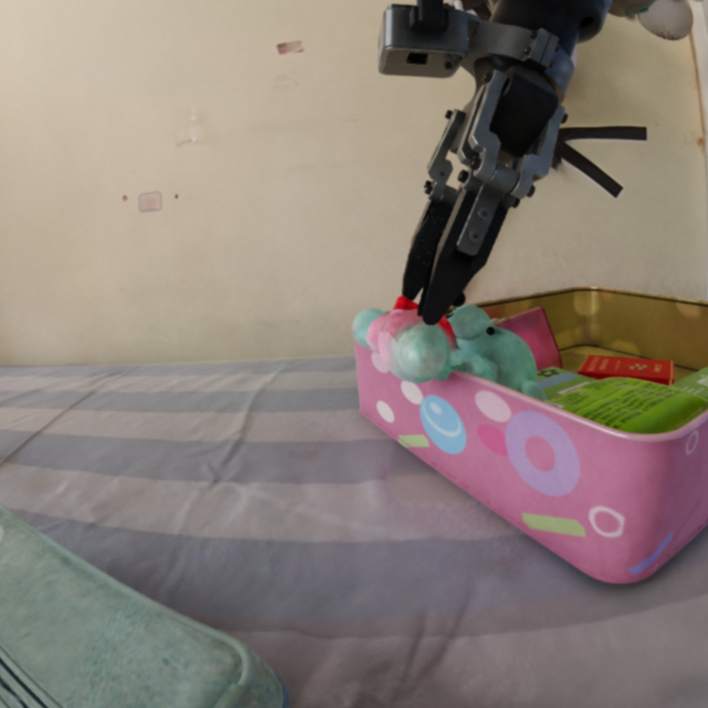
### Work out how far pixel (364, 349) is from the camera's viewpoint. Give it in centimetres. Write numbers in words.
thirty-six centimetres

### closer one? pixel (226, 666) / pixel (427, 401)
pixel (226, 666)

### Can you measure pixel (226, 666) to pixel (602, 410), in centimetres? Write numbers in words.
nineteen centimetres

